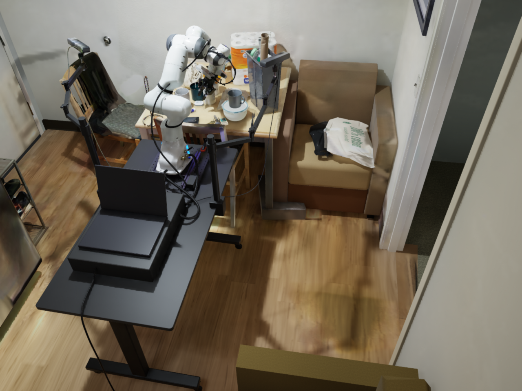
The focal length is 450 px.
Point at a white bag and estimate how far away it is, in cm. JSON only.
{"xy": [342, 137], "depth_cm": 304.4}
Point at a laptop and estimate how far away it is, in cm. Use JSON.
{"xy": [125, 223], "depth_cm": 206.4}
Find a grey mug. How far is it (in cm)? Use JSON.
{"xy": [233, 103], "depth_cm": 279.4}
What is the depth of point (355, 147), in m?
3.027
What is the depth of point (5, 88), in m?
3.592
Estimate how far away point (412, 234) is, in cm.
318.1
